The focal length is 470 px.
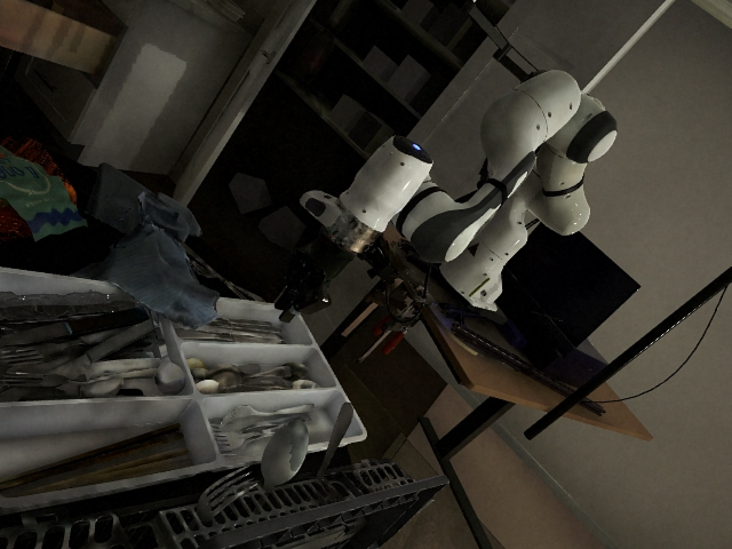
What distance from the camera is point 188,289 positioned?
709mm

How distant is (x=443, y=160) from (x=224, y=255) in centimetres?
121.2

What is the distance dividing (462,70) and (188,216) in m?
1.406

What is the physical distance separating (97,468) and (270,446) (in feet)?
0.637

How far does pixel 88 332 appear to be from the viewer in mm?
596

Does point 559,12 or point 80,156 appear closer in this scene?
point 559,12

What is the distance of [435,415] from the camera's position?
2597 millimetres

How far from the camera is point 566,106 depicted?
810mm

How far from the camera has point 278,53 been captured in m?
1.948

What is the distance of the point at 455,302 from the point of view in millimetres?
1392

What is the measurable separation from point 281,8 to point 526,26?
1.174 metres

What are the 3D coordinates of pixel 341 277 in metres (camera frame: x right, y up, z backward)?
(-0.111, -0.013, -2.142)

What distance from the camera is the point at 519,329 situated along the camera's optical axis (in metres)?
1.493

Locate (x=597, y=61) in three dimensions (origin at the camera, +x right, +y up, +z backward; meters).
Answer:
(0.782, 0.720, -1.598)

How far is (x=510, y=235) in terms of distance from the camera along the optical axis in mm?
1235

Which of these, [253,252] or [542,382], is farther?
[253,252]
